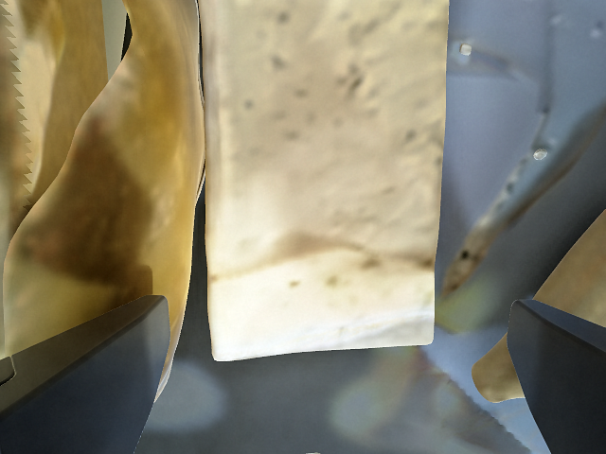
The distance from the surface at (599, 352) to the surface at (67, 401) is 7 cm.
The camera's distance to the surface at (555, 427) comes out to 9 cm.
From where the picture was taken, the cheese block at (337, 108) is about 11 cm away.
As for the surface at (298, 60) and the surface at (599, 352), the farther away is the surface at (298, 60).
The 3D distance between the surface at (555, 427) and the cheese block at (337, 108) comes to 7 cm.
